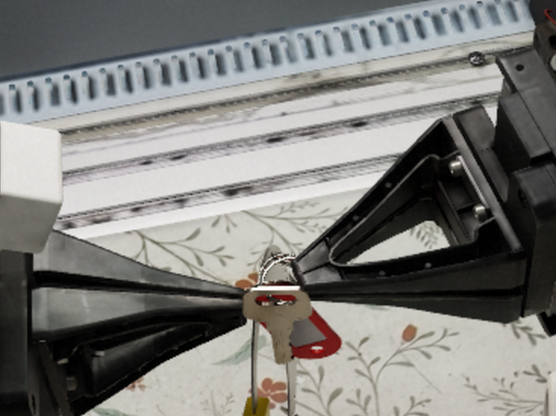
Q: Estimate the distance that separates the spot at (21, 315) and the red key tag at (293, 338).
A: 10.6 cm
Q: If you measured straight from the spot at (261, 380) to the spot at (290, 321) with a ruler, what would you get?
A: 22.2 cm
Q: In this picture, how far from the camera is the red key tag at (293, 338)?
A: 55.1 cm
Q: Taking 110 cm as the threshold, is the spot at (474, 398) beyond it from the camera? (yes/no)
A: no
Q: Guess how far the spot at (541, 34) is from the lens.
A: 85.0 cm
